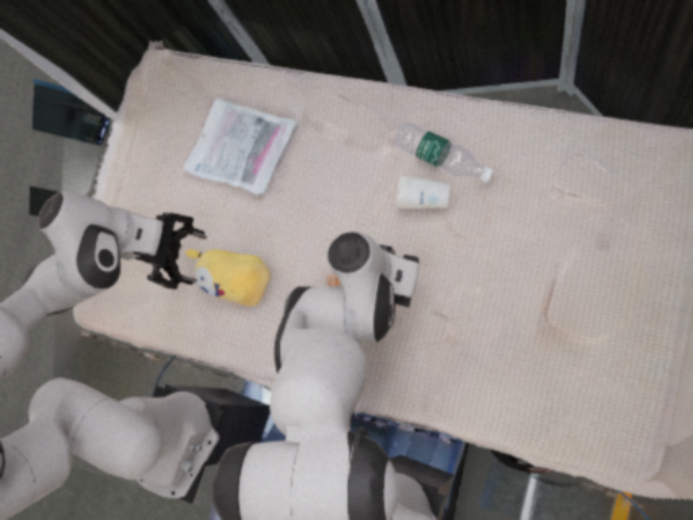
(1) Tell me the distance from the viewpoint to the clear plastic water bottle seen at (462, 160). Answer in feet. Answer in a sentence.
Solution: The clear plastic water bottle seen at (462, 160) appears at a camera distance of 4.9 feet.
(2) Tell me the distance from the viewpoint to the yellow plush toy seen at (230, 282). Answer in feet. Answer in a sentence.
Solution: The yellow plush toy seen at (230, 282) appears at a camera distance of 5.1 feet.
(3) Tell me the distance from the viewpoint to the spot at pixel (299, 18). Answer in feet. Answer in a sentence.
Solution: The spot at pixel (299, 18) appears at a camera distance of 6.7 feet.
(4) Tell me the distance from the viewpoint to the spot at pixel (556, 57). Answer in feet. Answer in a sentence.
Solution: The spot at pixel (556, 57) appears at a camera distance of 6.9 feet.
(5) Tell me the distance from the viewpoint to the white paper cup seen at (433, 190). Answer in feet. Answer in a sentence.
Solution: The white paper cup seen at (433, 190) appears at a camera distance of 4.9 feet.
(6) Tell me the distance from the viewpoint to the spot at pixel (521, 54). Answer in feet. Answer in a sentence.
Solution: The spot at pixel (521, 54) appears at a camera distance of 6.8 feet.
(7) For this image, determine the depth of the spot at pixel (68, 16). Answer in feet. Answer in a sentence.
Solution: The camera's distance to the spot at pixel (68, 16) comes out to 5.4 feet.
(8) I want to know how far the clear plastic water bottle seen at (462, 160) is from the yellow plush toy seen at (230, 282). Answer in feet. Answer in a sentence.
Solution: From the clear plastic water bottle seen at (462, 160) to the yellow plush toy seen at (230, 282) it is 1.8 feet.
